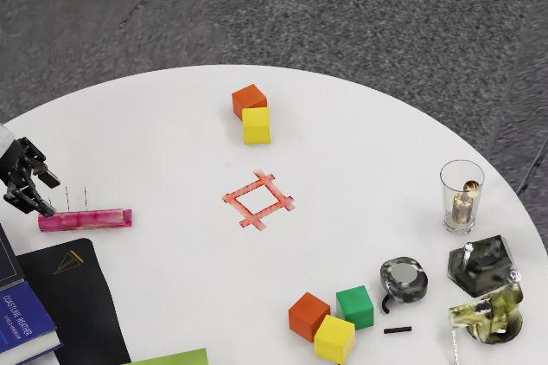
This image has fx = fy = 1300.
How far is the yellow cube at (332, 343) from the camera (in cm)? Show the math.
Real size ≈ 6.7 cm
Edges: (327, 359), (341, 320)
Size in the image = sqrt((341 - 327)^2 + (359 - 320)^2) = 41 px
Depth = focal length * real size / size in the image = 1300 * 6.7 / 41 = 212.4 cm
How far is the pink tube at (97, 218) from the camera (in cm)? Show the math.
Real size ≈ 16.3 cm
Edges: (38, 222), (132, 217)
Size in the image = sqrt((132 - 38)^2 + (222 - 217)^2) = 94 px
Depth = focal length * real size / size in the image = 1300 * 16.3 / 94 = 225.4 cm
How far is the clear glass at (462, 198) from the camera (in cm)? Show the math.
Real size ≈ 13.5 cm
Edges: (462, 159), (462, 234)
Size in the image = 234 - 159 = 75 px
Depth = focal length * real size / size in the image = 1300 * 13.5 / 75 = 234.0 cm
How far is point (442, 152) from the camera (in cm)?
240.6
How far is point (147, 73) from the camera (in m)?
2.588
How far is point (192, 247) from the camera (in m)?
2.253
